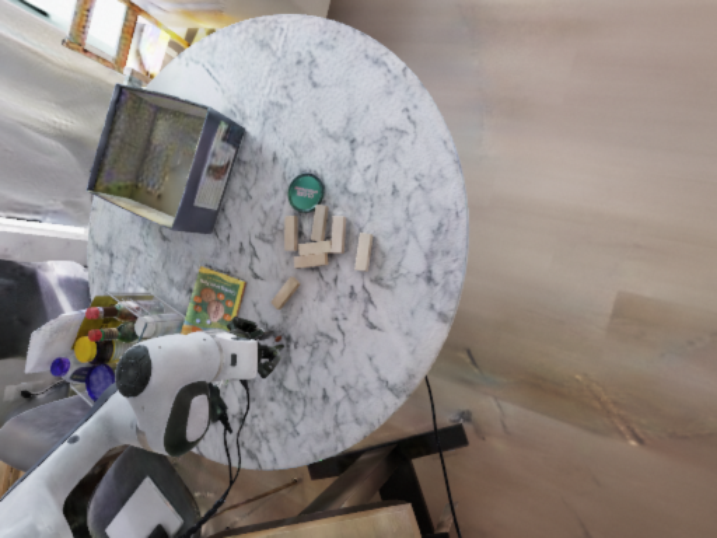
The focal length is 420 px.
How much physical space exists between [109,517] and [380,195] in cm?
153.6

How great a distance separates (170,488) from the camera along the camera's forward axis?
1.38 metres

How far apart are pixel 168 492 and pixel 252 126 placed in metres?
1.21

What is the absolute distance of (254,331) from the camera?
2.742 feet

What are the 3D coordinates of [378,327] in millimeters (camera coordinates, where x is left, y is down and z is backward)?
(-40, 115, -825)

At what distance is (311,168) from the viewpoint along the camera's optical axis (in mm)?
900

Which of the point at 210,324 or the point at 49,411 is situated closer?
the point at 210,324

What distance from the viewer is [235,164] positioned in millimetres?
980

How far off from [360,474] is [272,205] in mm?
836

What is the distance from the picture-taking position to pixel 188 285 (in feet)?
3.34

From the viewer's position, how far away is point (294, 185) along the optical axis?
35.81 inches

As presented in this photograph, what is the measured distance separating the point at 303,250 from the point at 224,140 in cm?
31.0

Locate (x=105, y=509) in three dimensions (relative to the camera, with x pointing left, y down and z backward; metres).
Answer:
(0.909, 0.863, -1.494)

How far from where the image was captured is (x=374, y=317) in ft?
2.72

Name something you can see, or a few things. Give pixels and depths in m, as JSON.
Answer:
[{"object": "white rectangular slab", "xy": [130, 521], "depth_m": 1.424}, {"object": "white packet", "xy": [41, 357], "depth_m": 0.891}, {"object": "wooden block", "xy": [340, 227], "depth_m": 0.850}, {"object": "chair", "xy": [97, 523], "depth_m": 1.494}, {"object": "dark blue open box", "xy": [150, 139], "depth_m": 1.087}]

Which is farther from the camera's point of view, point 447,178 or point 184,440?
point 447,178

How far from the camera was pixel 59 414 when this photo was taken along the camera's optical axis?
4.551 ft

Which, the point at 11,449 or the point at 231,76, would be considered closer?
the point at 231,76
